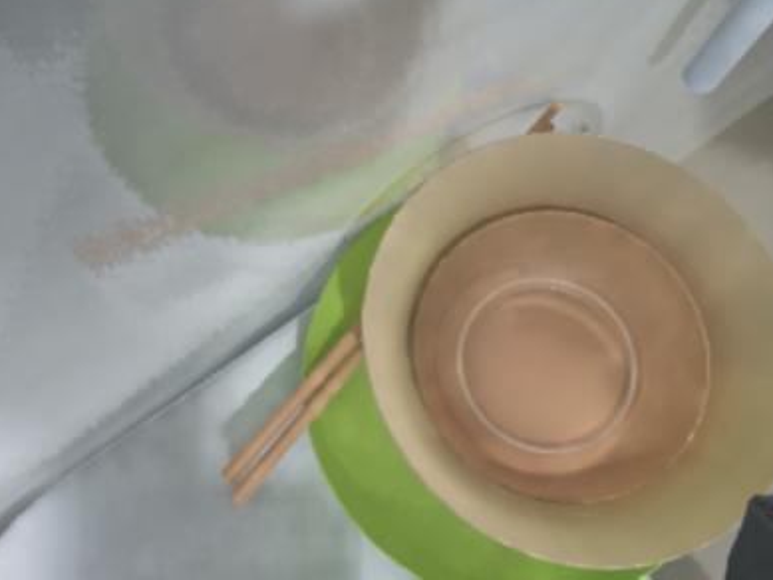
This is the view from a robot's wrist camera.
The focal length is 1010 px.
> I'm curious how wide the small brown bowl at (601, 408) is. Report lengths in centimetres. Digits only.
12.5
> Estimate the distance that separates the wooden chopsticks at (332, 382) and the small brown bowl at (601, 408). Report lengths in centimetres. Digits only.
12.0
